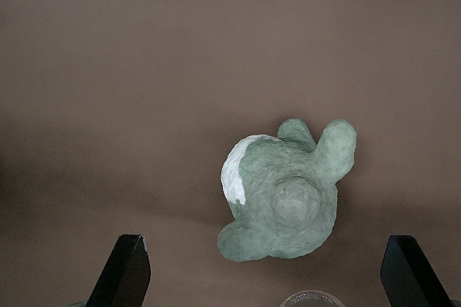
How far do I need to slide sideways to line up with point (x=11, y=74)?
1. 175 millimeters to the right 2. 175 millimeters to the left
2.
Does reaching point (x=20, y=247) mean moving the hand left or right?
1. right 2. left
2.
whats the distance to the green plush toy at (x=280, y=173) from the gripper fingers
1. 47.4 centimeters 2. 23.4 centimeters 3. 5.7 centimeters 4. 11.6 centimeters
3.
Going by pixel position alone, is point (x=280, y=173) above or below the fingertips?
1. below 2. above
2.
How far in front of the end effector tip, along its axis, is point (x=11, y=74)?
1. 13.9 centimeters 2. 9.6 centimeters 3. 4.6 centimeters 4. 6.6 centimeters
1.
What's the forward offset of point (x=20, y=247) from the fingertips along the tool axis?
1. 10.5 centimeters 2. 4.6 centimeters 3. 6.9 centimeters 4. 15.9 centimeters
1.
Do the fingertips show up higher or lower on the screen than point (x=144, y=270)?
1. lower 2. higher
2.
